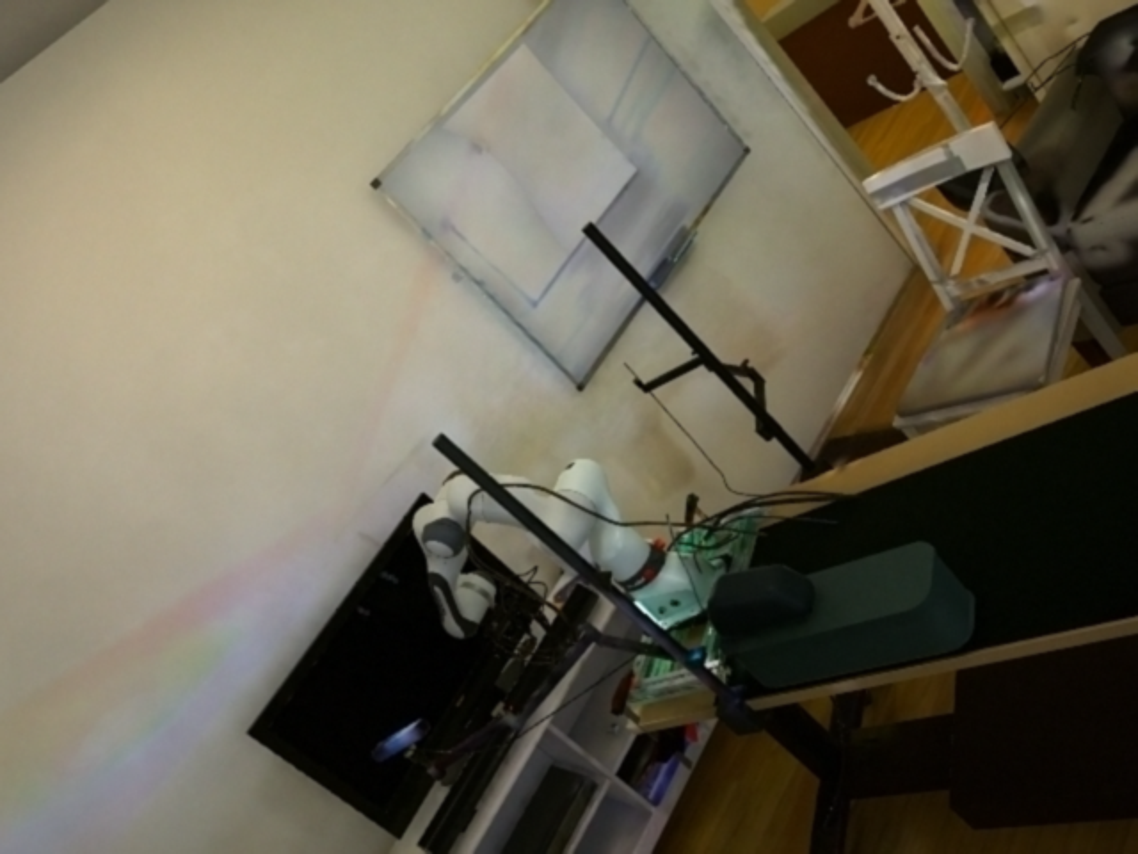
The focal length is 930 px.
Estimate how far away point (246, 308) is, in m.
2.61
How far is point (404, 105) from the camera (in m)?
2.92
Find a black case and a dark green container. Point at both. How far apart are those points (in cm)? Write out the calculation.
Black case: pixel (733, 605), depth ≈ 166.9 cm
Dark green container: pixel (857, 623), depth ≈ 153.1 cm
Offset across the image ≈ 18.1 cm
Depth offset = 166.9 - 153.1 = 13.8 cm
Straight-line distance = √(offset across the image² + depth offset²) = √(18.1² + 13.8²) = 22.8 cm
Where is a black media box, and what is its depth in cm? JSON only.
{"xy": [568, 789], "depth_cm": 261.5}
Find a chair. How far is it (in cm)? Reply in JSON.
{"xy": [948, 164], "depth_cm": 250.8}
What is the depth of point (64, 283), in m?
2.38
